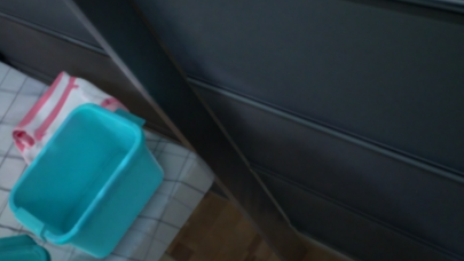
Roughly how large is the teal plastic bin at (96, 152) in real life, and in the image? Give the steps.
True size ≈ 21.4 cm
Opposite edges: (46, 242), (136, 115)
Apparent size = sqrt((136 - 46)^2 + (242 - 115)^2) = 156 px
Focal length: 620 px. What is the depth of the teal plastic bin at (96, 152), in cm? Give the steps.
Depth = focal length * true size / apparent size = 620 * 21.4 / 156 = 85.1 cm
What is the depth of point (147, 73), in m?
0.931
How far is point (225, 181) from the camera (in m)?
1.182
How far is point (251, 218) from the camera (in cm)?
130.2
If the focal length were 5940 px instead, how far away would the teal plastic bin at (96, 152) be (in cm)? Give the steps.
Depth = focal length * true size / apparent size = 5940 * 21.4 / 156 = 814.8 cm
